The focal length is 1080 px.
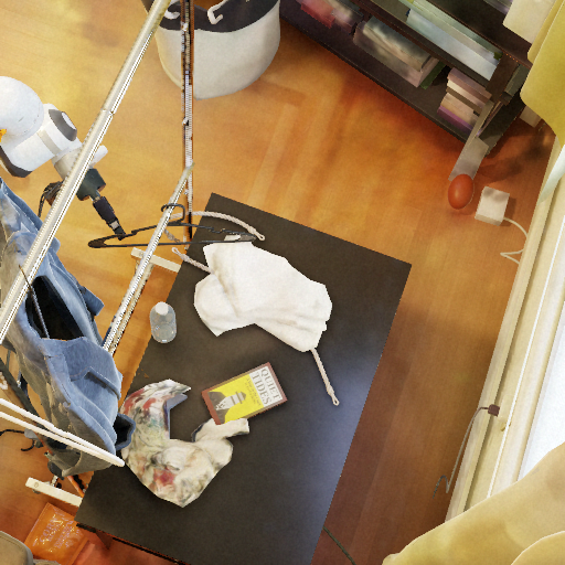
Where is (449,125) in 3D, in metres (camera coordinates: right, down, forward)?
(0.529, -0.498, 3.425)

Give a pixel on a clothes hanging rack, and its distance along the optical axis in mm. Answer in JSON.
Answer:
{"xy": [63, 204], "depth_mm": 1513}

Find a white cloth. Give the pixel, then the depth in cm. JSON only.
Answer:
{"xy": [230, 290], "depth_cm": 269.3}

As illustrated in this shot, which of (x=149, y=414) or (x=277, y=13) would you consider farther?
(x=277, y=13)

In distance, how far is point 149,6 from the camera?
3.118m

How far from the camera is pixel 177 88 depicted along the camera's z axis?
3.435 m

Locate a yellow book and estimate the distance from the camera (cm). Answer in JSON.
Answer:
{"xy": [228, 403], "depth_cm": 263.0}

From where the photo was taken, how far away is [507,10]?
294.2 cm

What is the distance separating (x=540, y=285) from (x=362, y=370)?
65.2 cm

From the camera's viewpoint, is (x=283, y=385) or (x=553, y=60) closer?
(x=553, y=60)

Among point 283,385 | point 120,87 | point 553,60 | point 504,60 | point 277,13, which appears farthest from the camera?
point 277,13

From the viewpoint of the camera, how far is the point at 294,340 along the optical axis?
8.866 ft

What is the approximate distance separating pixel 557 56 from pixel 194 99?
4.399 feet

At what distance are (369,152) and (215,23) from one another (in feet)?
2.089

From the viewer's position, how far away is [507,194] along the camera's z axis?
3.352 m

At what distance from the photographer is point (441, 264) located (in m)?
3.303

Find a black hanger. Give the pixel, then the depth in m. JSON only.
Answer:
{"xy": [242, 234], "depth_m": 2.551}

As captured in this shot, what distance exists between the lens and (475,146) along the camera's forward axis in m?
3.255

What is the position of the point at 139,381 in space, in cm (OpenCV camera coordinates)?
(-35.0, 24.2, 265.3)

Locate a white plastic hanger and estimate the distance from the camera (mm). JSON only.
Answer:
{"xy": [100, 455], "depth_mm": 1600}

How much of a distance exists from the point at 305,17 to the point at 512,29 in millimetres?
814

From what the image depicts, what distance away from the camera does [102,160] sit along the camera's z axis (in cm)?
333.5
